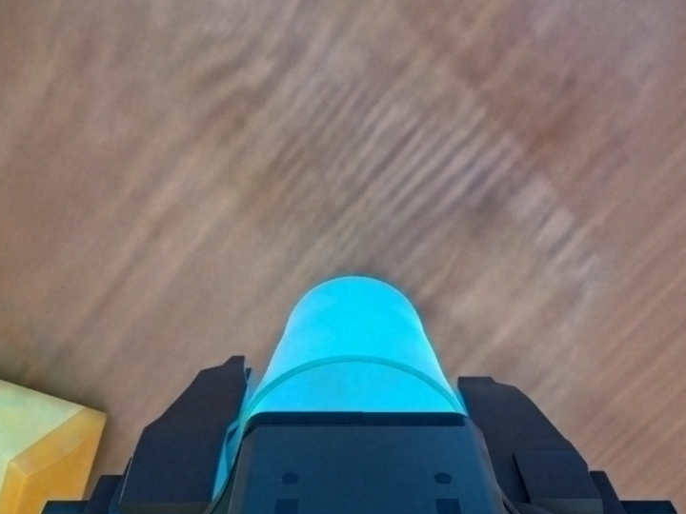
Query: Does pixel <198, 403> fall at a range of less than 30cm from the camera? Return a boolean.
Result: true
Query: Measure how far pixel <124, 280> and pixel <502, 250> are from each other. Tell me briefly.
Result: Going straight from pixel <124, 280> to pixel <502, 250> covers 9.7cm.
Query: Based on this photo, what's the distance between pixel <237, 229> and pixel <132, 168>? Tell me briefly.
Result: Going straight from pixel <237, 229> to pixel <132, 168> covers 3.0cm.
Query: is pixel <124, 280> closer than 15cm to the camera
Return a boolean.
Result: false
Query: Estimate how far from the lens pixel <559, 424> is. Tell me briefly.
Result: Along the camera's viewing axis, pixel <559, 424> is 22.1cm out.
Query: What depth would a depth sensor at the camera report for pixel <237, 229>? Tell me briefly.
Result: Seen from the camera, pixel <237, 229> lies at a depth of 20.3cm.
